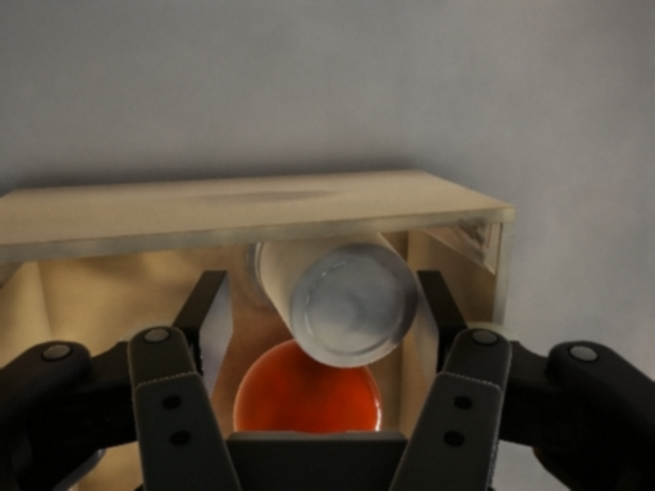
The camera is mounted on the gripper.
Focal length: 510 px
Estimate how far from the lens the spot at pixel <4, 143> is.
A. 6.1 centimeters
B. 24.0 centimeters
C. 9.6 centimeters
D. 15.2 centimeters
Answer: D
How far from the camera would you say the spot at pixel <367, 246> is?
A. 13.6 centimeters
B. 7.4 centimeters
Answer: A
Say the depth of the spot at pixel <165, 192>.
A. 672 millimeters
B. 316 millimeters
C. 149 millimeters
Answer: C
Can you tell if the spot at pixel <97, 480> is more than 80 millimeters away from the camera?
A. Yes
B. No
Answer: A
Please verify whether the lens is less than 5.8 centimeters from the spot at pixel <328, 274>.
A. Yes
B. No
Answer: B
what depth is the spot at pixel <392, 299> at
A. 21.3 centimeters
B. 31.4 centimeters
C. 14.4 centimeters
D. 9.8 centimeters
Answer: C
